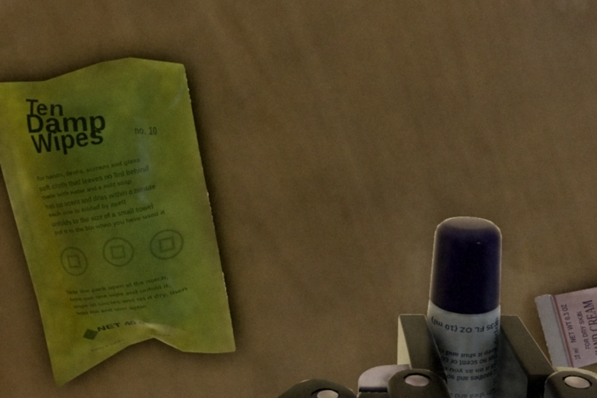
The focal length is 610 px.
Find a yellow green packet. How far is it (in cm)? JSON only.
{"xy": [87, 138], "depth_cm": 17.8}
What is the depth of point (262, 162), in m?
0.20
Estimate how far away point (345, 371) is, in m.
0.21
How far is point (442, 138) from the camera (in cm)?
19.9
